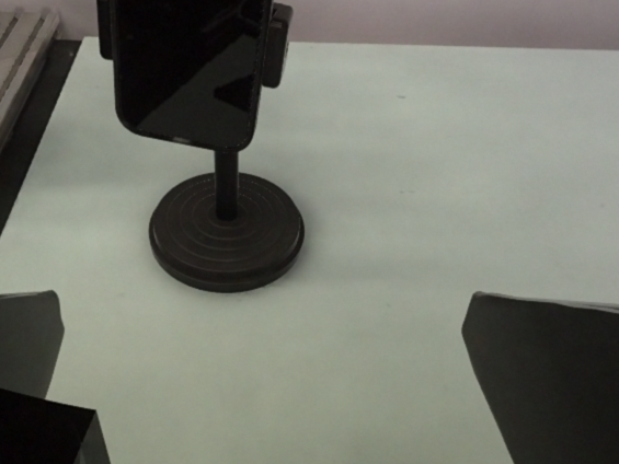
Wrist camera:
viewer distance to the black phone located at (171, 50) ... 11.5 inches
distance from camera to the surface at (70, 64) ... 24.8 inches
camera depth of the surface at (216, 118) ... 12.3 inches
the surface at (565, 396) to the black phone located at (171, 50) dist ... 9.8 inches
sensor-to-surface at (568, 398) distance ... 3.8 inches
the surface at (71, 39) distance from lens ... 26.2 inches
